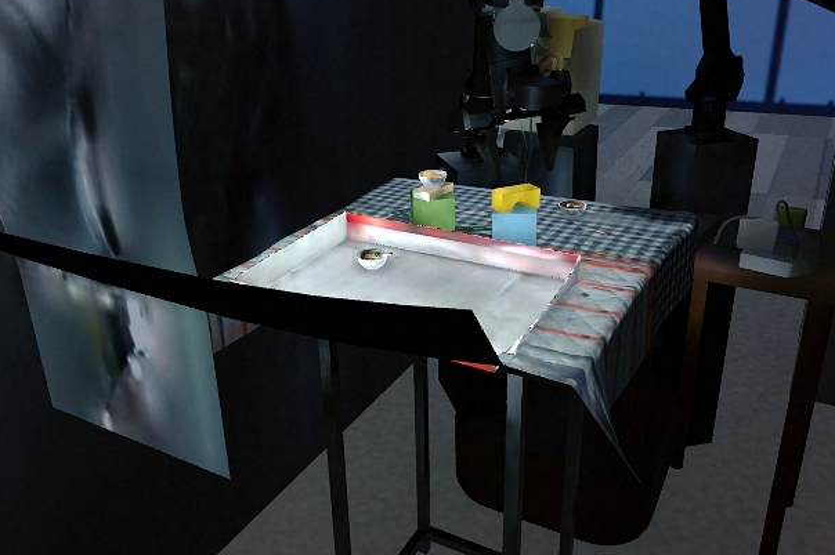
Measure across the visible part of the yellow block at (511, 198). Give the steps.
True span ≈ 6.6 cm
Opposite edges: (492, 202), (540, 194)
Span in pixels = √((540 − 492)² + (202 − 194)²) = 49 px
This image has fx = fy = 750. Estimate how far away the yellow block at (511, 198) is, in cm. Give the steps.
Distance = focal length × true span ÷ span in pixels = 750 × 6.6 ÷ 49 = 101.0 cm
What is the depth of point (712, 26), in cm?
149.9
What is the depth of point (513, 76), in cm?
99.5
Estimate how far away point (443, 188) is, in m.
1.104
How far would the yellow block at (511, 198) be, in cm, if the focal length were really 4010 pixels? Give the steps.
Distance = focal length × true span ÷ span in pixels = 4010 × 6.6 ÷ 49 = 540.1 cm
